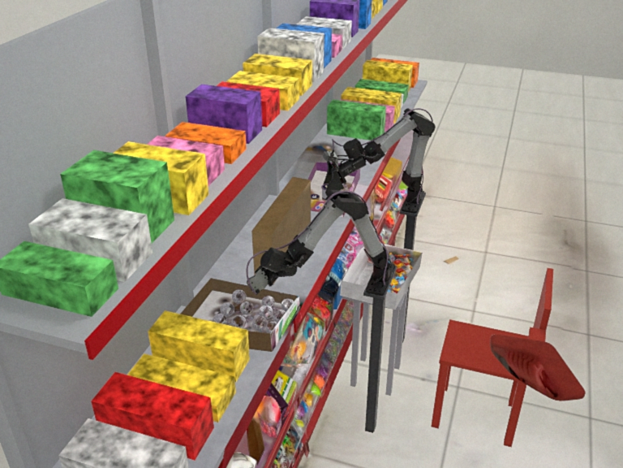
In the comparison between point x=249, y=303 and the red chair at x=470, y=348, the closer to the camera is point x=249, y=303.
The camera is separated from point x=396, y=301 by 2.76 metres.
The camera sees point x=259, y=304 at a depth of 2.46 metres.
Looking through the camera, point x=500, y=358 is about 2.39 metres away.
The picture puts point x=300, y=218 at a depth of 2.73 metres.
The real-world distance between point x=249, y=303 and the red chair at x=470, y=348 is approximately 1.04 metres.
